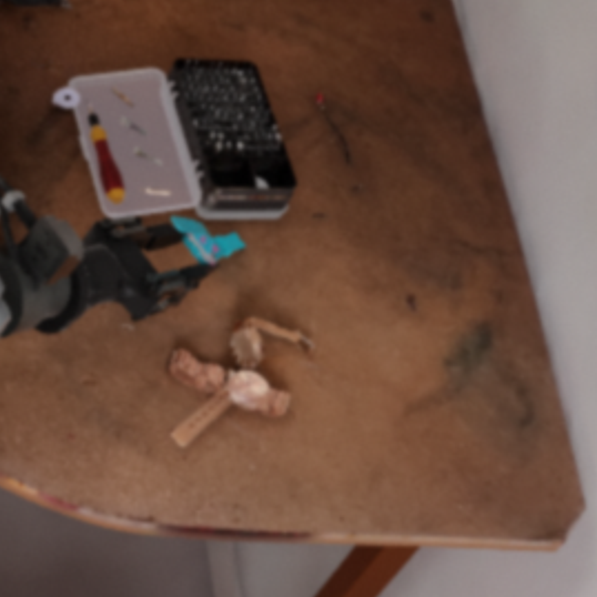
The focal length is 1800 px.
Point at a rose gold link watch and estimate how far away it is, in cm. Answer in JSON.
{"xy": [245, 387], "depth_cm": 161.5}
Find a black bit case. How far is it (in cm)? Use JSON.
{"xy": [189, 116], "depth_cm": 173.3}
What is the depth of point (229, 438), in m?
1.608
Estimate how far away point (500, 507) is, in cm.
168.8
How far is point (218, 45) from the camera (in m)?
1.867
